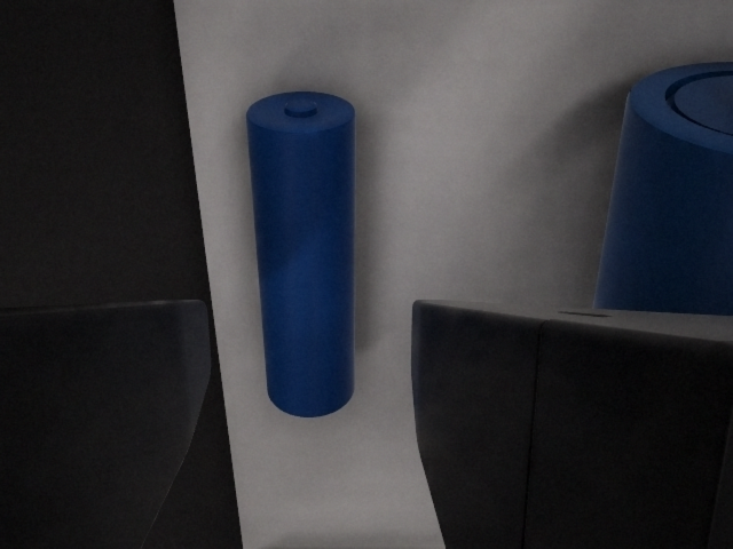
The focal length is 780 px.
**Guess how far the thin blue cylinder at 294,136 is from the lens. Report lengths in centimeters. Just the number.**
9.8

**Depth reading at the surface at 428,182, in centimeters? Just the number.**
11.8

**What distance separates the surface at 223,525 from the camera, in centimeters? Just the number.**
17.1

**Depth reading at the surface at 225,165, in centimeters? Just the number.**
11.7

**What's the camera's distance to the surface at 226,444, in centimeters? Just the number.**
15.7

